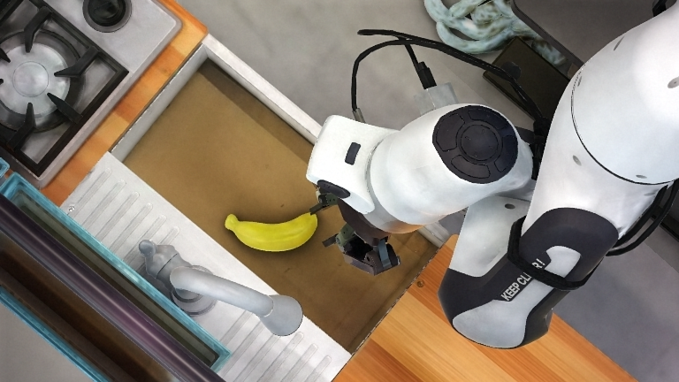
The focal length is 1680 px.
How far is the faucet @ (186, 284) to the tap lever @ (155, 251)? Roughly is fine. Answer: 16 cm
What's the depth to the yellow banana @ (260, 239)? Roughly is fine. Answer: 176 cm
how far is the yellow banana @ (260, 239) from the point at (89, 170) in real life
Roughly is fine. Answer: 19 cm
depth of the faucet @ (186, 284)
Roughly is fine. Answer: 148 cm
Which one is closer up, the point at (89, 170) or the point at (515, 112)? Answer: The point at (89, 170)
depth from camera for the tap lever @ (155, 251)
Roughly is fine. Answer: 163 cm
